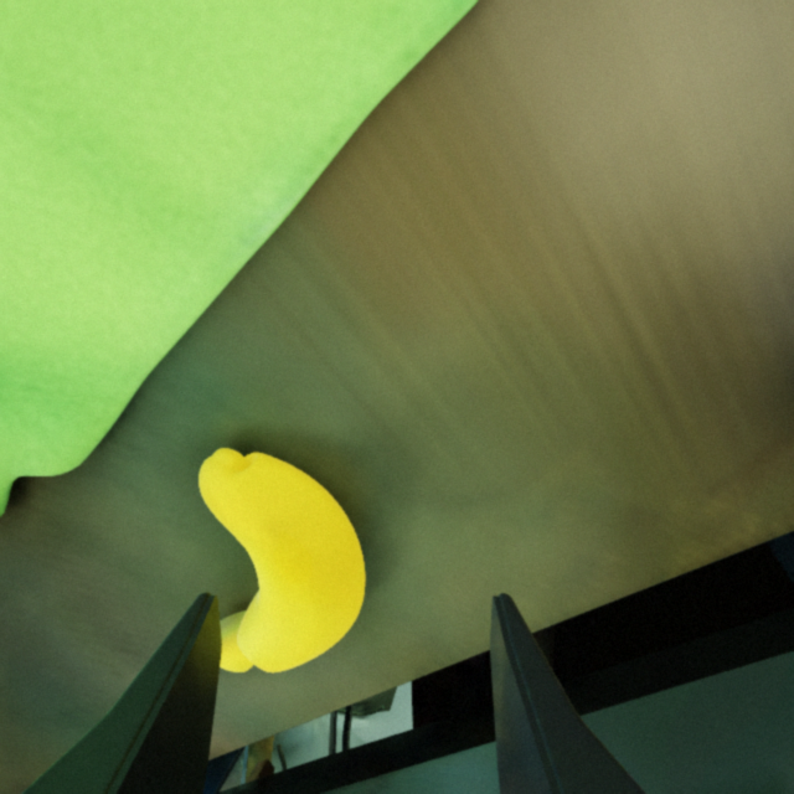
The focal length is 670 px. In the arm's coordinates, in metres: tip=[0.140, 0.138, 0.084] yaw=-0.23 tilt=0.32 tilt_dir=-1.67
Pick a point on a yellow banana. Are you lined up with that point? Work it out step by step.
Yellow banana: pixel (303, 519)
Spot straight below the gripper: (356, 486)
Offset right in the picture ≈ -0.009 m
Offset up in the picture ≈ 0.008 m, after correcting for the viewing angle (in raw pixels, the point is below the landing spot)
Picture right, in the arm's axes = (cos(yaw), sin(yaw)) = (cos(-0.23), sin(-0.23)) = (0.974, -0.228)
Picture up, in the arm's axes = (-sin(yaw), cos(yaw)) = (0.228, 0.974)
Move = offset right · picture right + offset up · picture up = -0.009 · (0.974, -0.228) + 0.008 · (0.228, 0.974) = (-0.007, 0.010) m
Target = tip + move = (0.140, 0.138) + (-0.007, 0.010) = (0.133, 0.148) m
Distance to move = √((-0.007)² + 0.010²) = 0.012 m
Lined up (within 0.02 m)? 0.012 < 0.02, so yes
